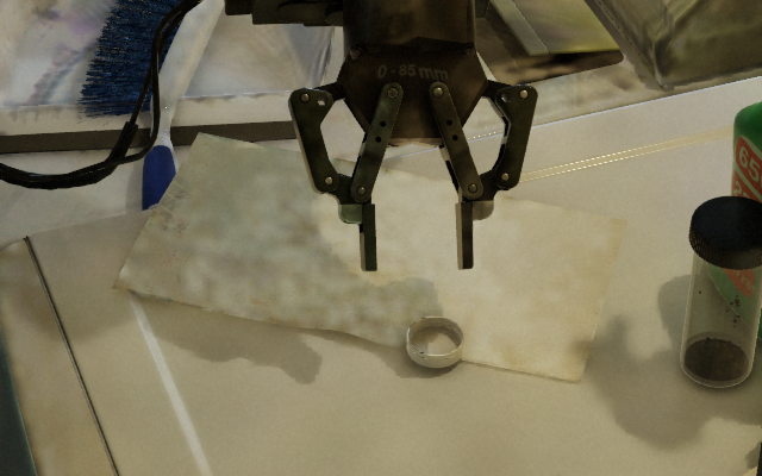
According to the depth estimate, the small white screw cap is 1.4 metres from the camera.
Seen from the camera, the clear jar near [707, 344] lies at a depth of 1.4 metres.
